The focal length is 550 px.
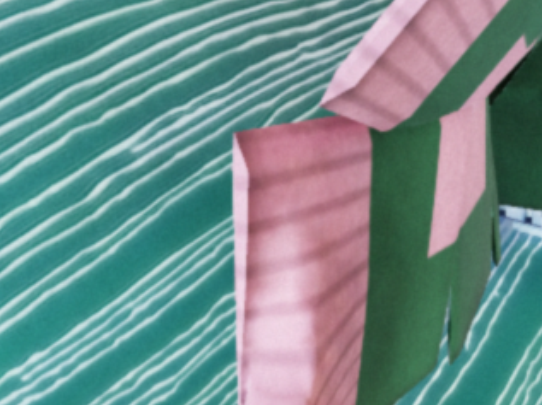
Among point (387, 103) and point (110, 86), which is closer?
point (387, 103)

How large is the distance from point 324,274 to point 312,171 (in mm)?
17

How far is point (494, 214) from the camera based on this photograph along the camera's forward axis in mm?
224

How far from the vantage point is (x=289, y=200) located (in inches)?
3.47

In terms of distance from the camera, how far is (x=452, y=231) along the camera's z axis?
0.456ft

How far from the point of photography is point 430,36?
8.4 centimetres

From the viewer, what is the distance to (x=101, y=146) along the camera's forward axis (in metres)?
0.251

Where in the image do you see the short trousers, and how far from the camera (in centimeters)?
(484, 103), 19.7 centimeters

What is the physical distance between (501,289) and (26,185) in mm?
447

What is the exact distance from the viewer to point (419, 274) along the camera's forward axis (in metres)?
0.131

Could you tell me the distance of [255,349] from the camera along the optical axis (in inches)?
3.31

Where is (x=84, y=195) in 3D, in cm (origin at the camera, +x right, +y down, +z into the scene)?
(-8.8, -0.3, 25.0)

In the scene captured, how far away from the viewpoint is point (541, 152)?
0.872 ft

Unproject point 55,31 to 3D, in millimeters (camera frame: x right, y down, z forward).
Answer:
(-95, -75, 222)

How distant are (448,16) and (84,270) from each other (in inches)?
8.78

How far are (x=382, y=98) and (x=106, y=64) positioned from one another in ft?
0.616
